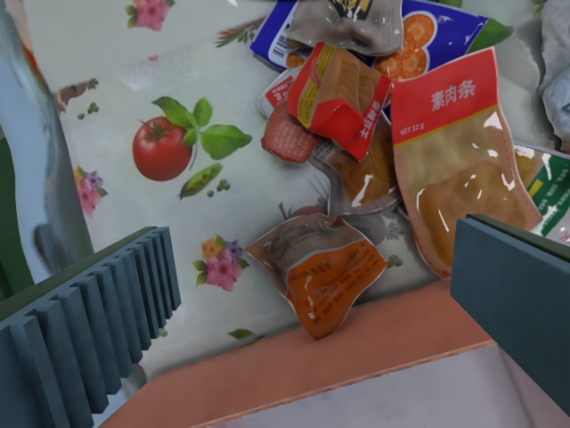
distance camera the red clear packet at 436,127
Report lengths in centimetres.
The depth is 20.9 cm.
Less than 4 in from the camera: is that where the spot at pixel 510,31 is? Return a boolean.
False
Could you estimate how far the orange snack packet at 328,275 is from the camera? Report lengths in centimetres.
Somewhere near 23.1 cm.
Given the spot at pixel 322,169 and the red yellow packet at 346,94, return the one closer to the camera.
The red yellow packet at 346,94.
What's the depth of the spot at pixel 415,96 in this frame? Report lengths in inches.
The depth is 7.7 in.
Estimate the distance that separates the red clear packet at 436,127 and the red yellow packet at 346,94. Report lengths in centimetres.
Around 7.1 cm, point to point.
